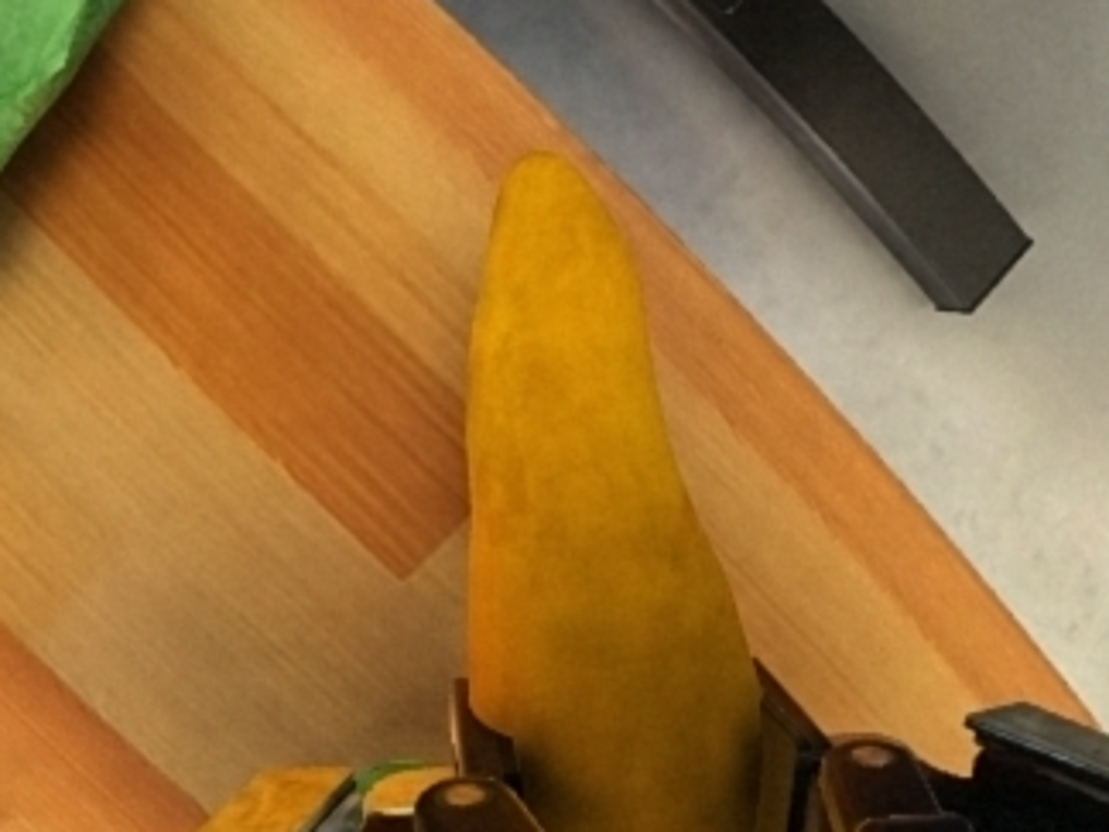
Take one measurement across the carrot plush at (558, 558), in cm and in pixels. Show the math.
True size ≈ 3.1 cm
Opposite edges: (469, 585), (697, 517)
Size in the image = √((697 − 469)² + (585 − 517)²) = 238 px
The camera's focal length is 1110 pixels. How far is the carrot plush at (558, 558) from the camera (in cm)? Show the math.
Distance = focal length × true size ÷ size in the image = 1110 × 3.1 ÷ 238 = 14.5 cm
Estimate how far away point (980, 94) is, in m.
0.724
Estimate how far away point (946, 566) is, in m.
0.191
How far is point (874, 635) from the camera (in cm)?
19.3
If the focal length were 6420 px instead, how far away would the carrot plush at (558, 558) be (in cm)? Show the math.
Distance = focal length × true size ÷ size in the image = 6420 × 3.1 ÷ 238 = 83.6 cm
